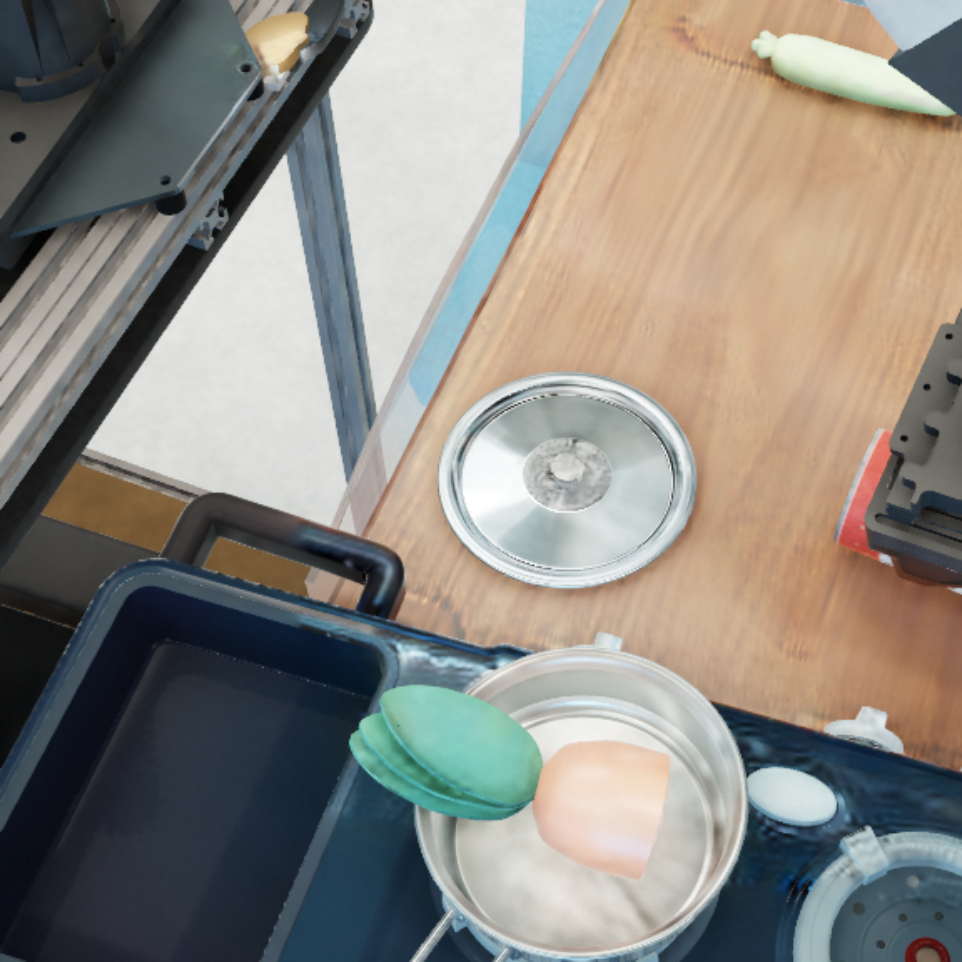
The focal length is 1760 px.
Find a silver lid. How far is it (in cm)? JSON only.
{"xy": [548, 516], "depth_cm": 66.3}
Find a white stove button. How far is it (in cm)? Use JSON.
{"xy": [770, 797], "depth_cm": 56.0}
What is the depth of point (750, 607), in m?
0.649
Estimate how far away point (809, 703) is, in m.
0.628
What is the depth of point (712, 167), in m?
0.770
